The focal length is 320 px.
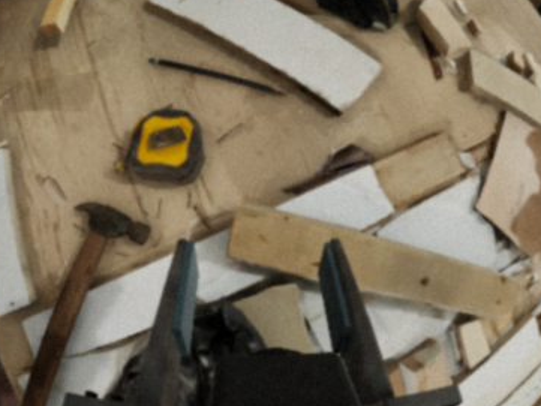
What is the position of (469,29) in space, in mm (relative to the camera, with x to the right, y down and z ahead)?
(350, -302, 433)

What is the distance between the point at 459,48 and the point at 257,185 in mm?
366

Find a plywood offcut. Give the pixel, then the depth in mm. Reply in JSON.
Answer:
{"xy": [523, 189], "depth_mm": 376}

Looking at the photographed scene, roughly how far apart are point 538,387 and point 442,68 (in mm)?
518

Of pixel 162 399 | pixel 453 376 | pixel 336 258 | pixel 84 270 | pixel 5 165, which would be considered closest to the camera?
pixel 162 399

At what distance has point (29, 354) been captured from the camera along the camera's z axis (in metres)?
0.293

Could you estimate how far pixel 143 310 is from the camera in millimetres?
301

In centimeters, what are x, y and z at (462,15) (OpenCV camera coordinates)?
(34.3, -33.0, 43.6)

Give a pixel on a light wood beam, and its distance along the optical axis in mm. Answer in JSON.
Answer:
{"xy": [394, 273], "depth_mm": 295}

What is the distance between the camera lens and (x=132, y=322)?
297 mm

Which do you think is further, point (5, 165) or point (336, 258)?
point (5, 165)

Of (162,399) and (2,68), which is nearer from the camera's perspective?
(162,399)

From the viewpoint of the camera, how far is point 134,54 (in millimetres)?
370

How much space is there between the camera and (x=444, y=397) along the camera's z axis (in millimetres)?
71

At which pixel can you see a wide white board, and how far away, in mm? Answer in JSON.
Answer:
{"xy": [271, 36], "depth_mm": 369}

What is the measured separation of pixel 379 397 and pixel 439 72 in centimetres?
46.6

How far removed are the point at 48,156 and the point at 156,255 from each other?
0.639 feet

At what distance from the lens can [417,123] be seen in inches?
15.32

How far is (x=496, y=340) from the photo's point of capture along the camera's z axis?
35.0 cm

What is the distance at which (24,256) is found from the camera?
30.9 centimetres
